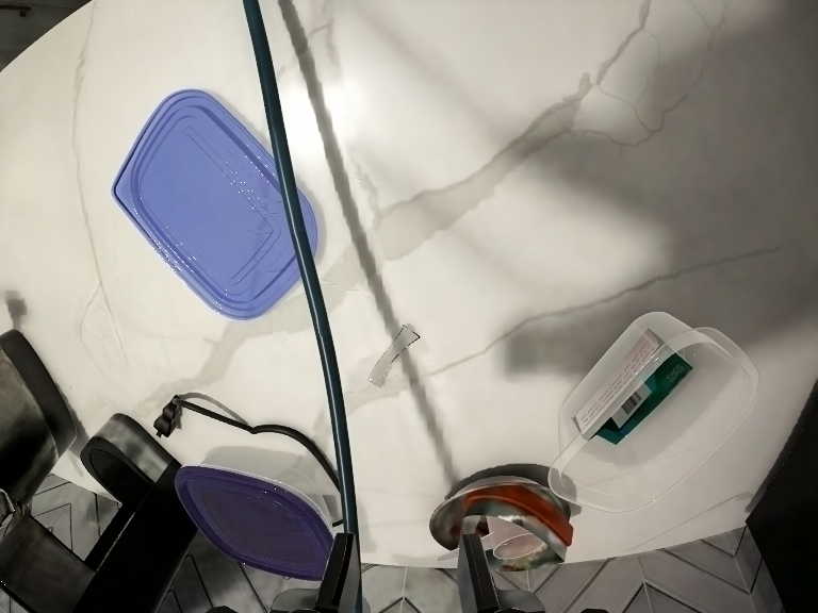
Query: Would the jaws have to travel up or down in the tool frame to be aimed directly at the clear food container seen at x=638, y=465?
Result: You'd move down.
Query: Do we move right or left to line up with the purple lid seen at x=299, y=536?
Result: I'm going with left.
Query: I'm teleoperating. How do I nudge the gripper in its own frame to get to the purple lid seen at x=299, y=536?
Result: Move the gripper 10.3 cm left, 15.1 cm down and 19.1 cm forward.
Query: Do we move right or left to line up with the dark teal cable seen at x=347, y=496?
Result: I'm going with left.
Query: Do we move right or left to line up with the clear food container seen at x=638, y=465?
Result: I'm going with right.
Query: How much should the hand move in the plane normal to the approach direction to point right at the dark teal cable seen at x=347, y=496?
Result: Move 3.3 cm left and 2.8 cm down.
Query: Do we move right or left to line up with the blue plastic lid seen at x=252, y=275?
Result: I'm going with left.
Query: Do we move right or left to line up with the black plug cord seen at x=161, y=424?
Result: I'm going with left.
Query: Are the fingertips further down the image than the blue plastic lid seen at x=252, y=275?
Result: Yes.
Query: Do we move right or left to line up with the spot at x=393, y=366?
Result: I'm going with left.
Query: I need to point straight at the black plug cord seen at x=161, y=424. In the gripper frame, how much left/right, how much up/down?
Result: The sideways and vertical offset from the gripper's axis to the black plug cord seen at x=161, y=424 is 24.7 cm left and 5.1 cm down.
